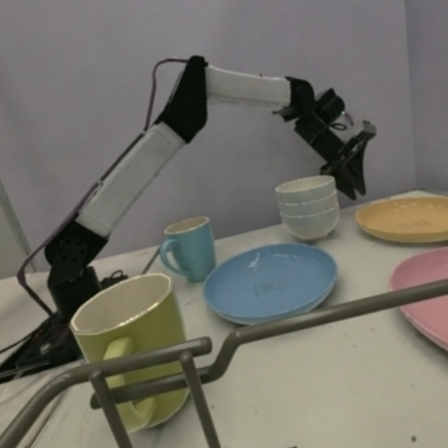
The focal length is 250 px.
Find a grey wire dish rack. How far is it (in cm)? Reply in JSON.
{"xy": [22, 422], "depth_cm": 5.9}
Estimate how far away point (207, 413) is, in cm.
7.1
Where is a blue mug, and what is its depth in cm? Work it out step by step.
Location: (193, 254)
Edges: (181, 221), (193, 283)
Span in the image = √((193 − 181)² + (283 − 221)²) = 63 px
Real span ≈ 11.8 cm
Distance from the camera = focal length × real span ÷ span in the image = 250 × 11.8 ÷ 63 = 46.8 cm
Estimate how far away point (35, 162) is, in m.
0.62
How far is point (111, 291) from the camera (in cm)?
25.1
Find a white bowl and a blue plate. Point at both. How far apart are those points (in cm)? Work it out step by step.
White bowl: at (292, 195), depth ≈ 47.0 cm
Blue plate: at (277, 292), depth ≈ 36.5 cm
Gap in the image plane ≈ 14.6 cm
Depth gap = 47.0 − 36.5 = 10.5 cm
Distance = √(gap in the image plane² + depth gap²) = √(14.6² + 10.5²) = 18.0 cm
